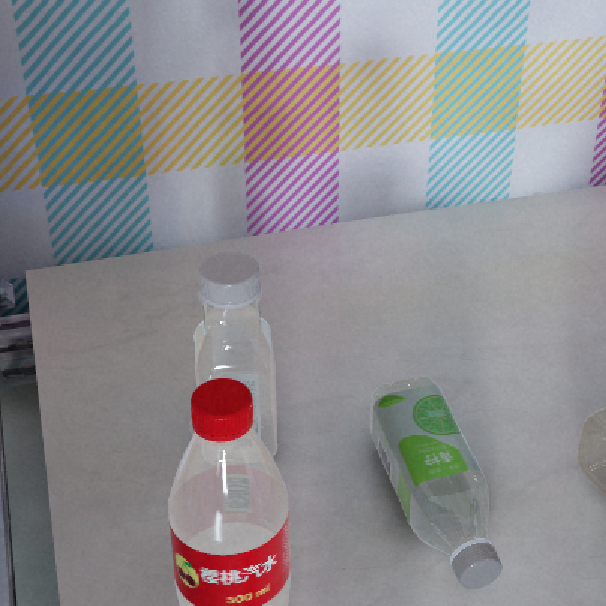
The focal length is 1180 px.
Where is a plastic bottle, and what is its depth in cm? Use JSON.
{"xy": [455, 521], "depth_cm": 77.8}
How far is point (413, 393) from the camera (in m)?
0.851
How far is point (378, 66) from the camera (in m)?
1.041
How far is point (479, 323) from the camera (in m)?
1.011
